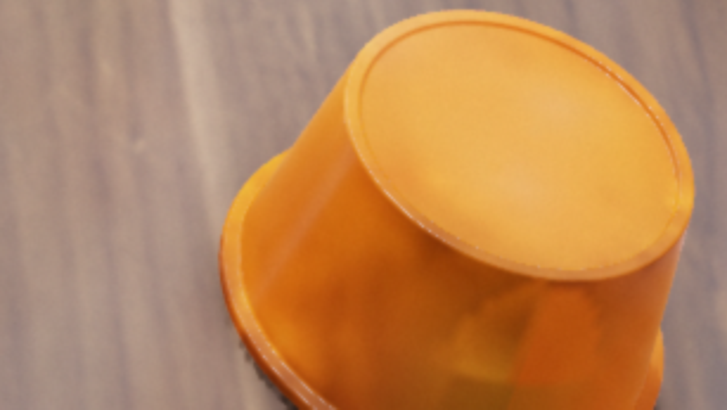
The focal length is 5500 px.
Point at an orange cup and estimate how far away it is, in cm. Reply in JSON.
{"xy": [448, 143], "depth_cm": 70.9}
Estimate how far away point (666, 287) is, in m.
0.71
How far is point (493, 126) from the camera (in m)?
0.71
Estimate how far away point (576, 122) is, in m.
0.72
